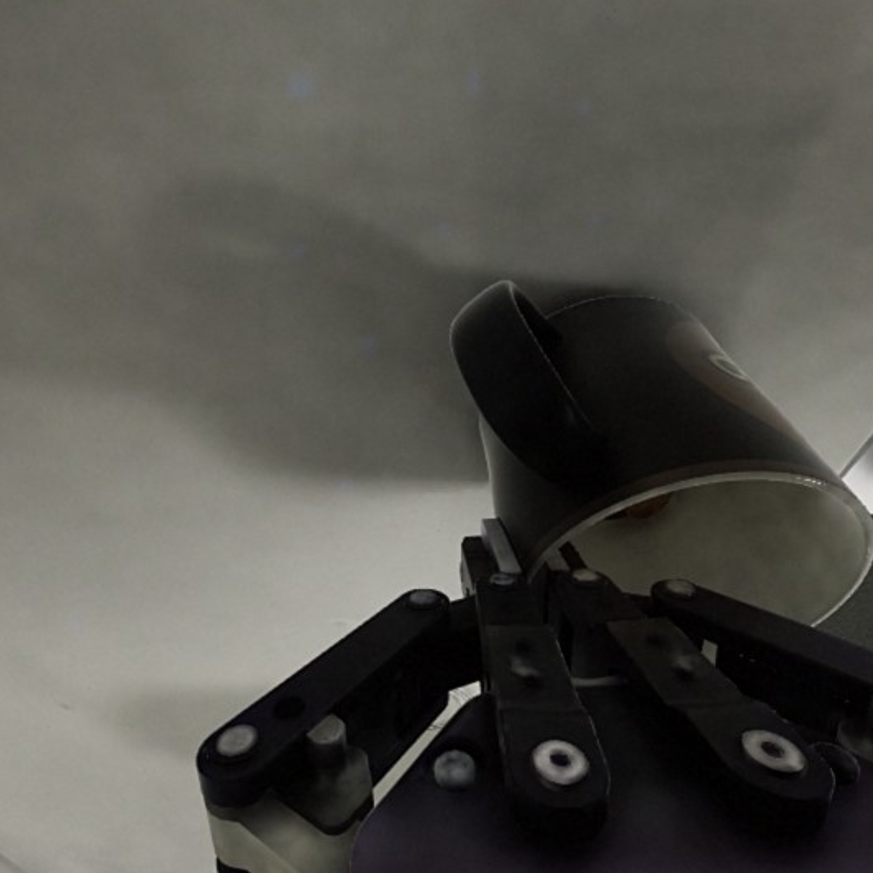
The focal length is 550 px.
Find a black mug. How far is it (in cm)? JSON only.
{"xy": [760, 501], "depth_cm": 17.5}
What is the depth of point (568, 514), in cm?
12.8
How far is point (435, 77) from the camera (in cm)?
14.3
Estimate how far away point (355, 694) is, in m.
0.092
